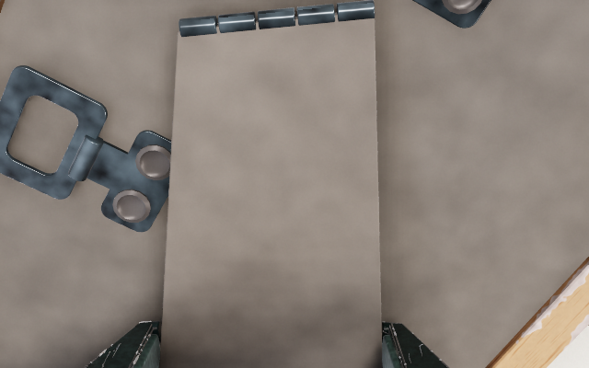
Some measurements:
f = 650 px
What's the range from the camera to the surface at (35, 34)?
0.094 m

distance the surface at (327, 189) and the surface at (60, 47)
0.045 m

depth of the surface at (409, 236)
0.111 m

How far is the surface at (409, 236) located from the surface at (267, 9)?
0.045 m

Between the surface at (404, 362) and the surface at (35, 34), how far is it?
0.074 m

